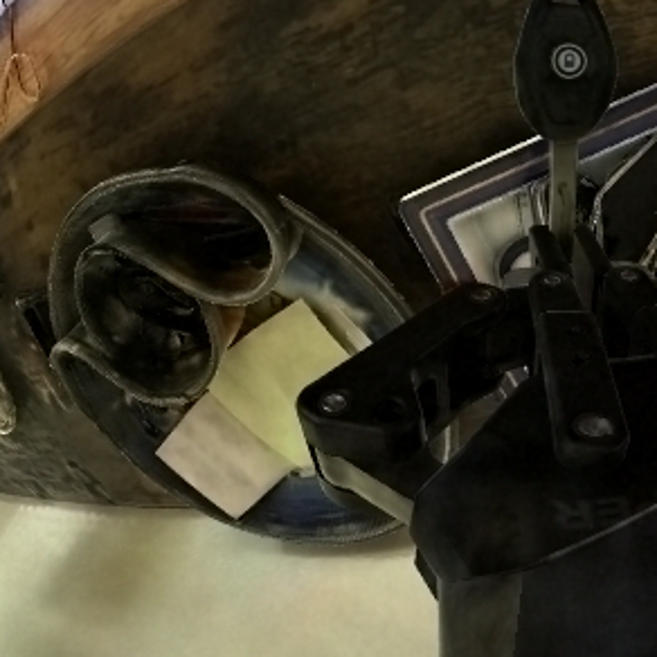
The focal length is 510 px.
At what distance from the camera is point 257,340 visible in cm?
30.0

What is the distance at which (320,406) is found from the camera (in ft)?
0.308

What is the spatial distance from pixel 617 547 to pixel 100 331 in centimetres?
32.6

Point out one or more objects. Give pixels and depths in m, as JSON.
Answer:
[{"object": "black car key", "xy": [550, 75], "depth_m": 0.122}]

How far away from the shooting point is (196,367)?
0.325 meters

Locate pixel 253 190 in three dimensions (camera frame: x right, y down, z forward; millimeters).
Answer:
(-34, -59, 220)

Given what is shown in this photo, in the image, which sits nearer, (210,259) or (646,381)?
(646,381)

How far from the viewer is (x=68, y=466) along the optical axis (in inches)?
21.34

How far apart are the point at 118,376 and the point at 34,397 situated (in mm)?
241

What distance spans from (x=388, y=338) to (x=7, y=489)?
0.831 metres

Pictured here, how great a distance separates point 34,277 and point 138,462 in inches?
6.30

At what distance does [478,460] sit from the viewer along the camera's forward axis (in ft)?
0.261

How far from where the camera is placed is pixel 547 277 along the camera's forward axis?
4.64 inches

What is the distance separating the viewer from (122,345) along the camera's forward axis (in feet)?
1.089

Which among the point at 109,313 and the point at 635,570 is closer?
the point at 635,570

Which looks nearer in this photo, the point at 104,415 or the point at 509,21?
the point at 509,21

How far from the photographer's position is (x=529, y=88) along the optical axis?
0.125 m

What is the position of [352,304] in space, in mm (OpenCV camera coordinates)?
(13, -13, 274)
